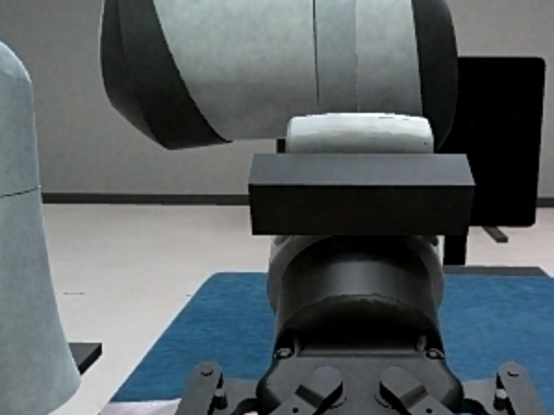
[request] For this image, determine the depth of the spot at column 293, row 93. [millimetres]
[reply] 332 millimetres
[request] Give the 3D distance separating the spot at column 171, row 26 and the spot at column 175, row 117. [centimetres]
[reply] 4.3 centimetres
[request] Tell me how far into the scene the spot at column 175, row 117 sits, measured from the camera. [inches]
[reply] 13.5 inches
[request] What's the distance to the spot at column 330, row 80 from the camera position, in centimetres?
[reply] 32.7 centimetres
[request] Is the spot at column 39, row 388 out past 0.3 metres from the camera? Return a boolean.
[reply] true
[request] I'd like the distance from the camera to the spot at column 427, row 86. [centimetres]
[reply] 33.2 centimetres
